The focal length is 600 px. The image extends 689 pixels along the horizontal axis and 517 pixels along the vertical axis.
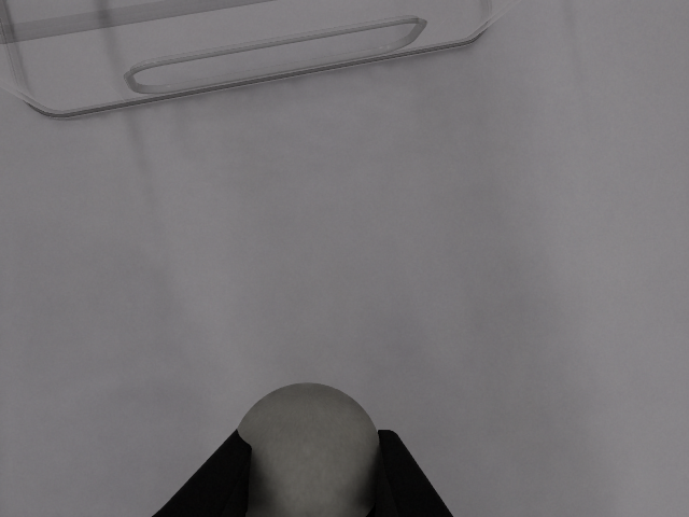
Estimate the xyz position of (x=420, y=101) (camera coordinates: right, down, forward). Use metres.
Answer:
(0.026, -0.054, 0.208)

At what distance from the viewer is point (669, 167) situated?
0.225m

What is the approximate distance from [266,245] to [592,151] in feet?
0.403

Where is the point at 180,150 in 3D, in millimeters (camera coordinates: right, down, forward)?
(-53, -35, 195)

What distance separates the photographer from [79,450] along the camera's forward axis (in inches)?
7.72

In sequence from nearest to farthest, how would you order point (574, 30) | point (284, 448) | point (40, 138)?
1. point (284, 448)
2. point (40, 138)
3. point (574, 30)

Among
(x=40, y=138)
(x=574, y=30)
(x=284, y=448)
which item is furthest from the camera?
(x=574, y=30)

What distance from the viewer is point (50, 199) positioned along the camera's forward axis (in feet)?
0.622

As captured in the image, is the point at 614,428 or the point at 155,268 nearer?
the point at 155,268

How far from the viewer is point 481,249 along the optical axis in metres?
0.215

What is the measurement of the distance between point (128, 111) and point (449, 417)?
5.94 inches

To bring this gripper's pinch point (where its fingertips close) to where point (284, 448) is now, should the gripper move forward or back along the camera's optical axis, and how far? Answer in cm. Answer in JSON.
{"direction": "back", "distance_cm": 1.8}

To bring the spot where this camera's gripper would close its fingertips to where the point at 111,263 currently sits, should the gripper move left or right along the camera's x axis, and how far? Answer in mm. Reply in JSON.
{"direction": "left", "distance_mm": 70}

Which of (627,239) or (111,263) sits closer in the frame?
(111,263)

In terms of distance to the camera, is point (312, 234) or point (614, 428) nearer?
point (312, 234)

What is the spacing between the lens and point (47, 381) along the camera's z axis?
19.3 centimetres

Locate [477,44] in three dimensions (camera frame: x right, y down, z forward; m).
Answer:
(0.046, -0.074, 0.210)

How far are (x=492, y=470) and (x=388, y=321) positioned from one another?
0.069 m

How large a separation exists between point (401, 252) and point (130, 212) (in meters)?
0.091

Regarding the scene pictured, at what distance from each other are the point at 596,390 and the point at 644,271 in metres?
0.048

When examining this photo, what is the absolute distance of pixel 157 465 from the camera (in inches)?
7.90

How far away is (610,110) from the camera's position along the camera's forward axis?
220 millimetres

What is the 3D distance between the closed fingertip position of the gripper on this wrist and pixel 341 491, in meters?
0.018

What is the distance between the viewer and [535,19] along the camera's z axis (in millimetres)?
213

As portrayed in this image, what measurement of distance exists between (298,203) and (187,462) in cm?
9.5

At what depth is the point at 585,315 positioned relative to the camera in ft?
0.733

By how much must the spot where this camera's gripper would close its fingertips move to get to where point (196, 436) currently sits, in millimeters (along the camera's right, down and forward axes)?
(-45, 25, 95)
